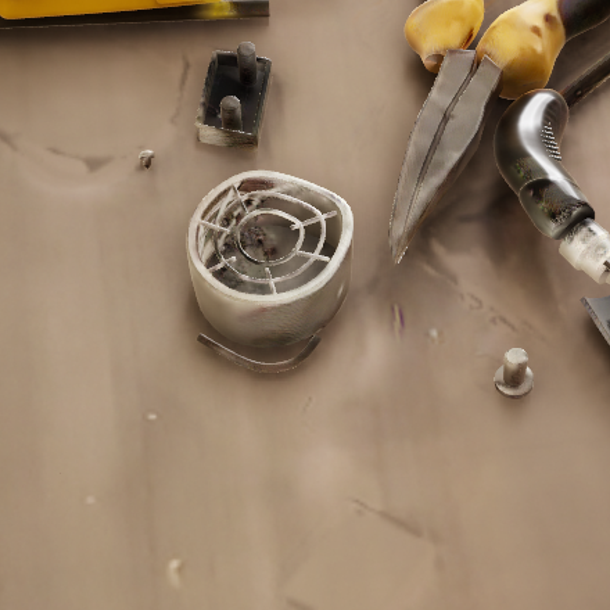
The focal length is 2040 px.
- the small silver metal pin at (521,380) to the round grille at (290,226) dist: 7.7 centimetres.
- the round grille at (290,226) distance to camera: 54.1 centimetres.
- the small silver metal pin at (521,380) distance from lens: 50.9 centimetres.
